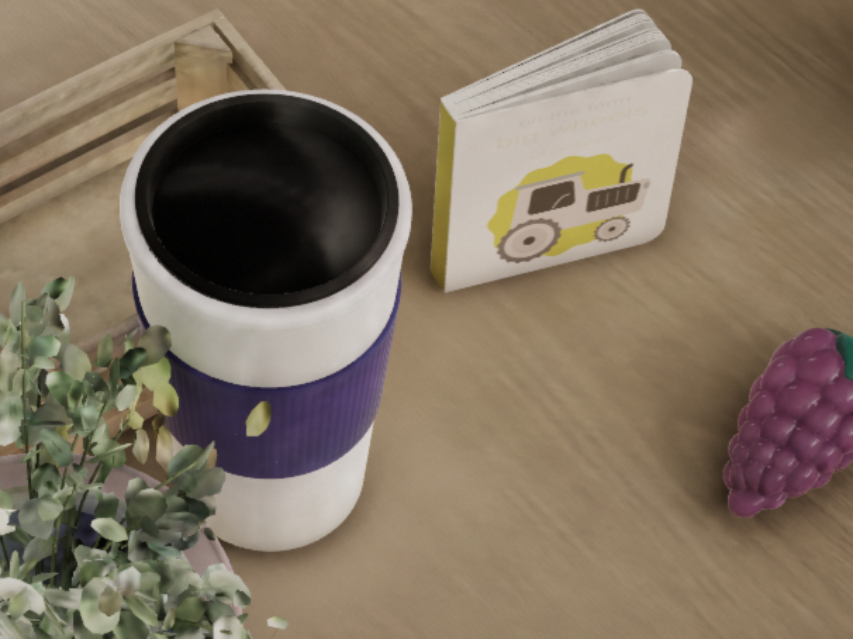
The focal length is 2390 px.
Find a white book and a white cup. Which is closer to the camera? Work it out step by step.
White book: at (587, 151), depth ≈ 86.2 cm
White cup: at (318, 439), depth ≈ 77.2 cm
Comparison: 77.2 < 86.2
Closer: white cup
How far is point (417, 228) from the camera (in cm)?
92.6
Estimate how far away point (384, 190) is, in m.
0.733
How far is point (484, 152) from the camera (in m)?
0.845
